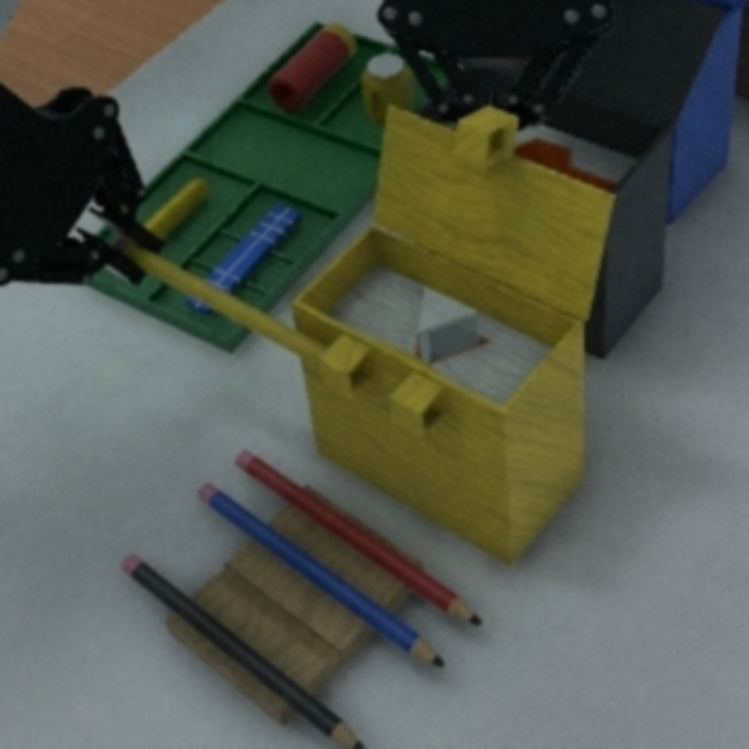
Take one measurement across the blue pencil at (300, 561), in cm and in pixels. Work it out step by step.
Physical size: about 12.7 cm
Opposite edges: (201, 489), (443, 665)
Size in the image = sqrt((443 - 201)^2 + (665 - 489)^2) = 299 px
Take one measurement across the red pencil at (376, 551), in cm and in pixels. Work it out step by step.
Physical size: about 12.9 cm
Opposite edges: (237, 453), (481, 624)
Size in the image = sqrt((481 - 237)^2 + (624 - 453)^2) = 298 px
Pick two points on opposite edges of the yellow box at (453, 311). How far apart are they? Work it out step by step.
Physical size: about 10.8 cm
Opposite edges: (339, 254), (583, 376)
Size in the image = sqrt((583 - 339)^2 + (376 - 254)^2) = 273 px
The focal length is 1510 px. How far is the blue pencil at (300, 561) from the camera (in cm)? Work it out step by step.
Depth = focal length * physical size / size in the image = 1510 * 12.7 / 299 = 64.1 cm
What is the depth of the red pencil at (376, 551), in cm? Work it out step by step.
Depth = focal length * physical size / size in the image = 1510 * 12.9 / 298 = 65.4 cm
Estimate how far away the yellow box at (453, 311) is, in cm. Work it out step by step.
Depth = focal length * physical size / size in the image = 1510 * 10.8 / 273 = 59.7 cm
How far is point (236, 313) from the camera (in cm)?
61.8
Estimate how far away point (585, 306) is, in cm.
57.0
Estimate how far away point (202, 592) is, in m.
0.62
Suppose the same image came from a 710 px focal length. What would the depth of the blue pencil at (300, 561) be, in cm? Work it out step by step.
Depth = focal length * physical size / size in the image = 710 * 12.7 / 299 = 30.2 cm
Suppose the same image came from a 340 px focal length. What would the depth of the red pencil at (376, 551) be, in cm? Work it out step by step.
Depth = focal length * physical size / size in the image = 340 * 12.9 / 298 = 14.7 cm
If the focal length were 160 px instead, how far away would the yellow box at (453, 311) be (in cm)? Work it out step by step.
Depth = focal length * physical size / size in the image = 160 * 10.8 / 273 = 6.3 cm
